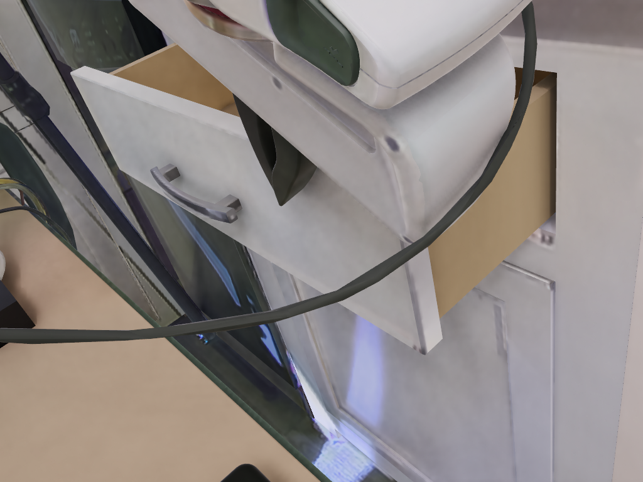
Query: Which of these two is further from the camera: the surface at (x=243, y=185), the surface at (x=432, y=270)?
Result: The surface at (x=243, y=185).
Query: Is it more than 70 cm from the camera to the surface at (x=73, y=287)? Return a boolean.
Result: False
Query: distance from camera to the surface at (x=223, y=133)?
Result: 39.1 cm.
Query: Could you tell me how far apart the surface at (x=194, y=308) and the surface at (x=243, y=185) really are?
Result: 96.9 cm.
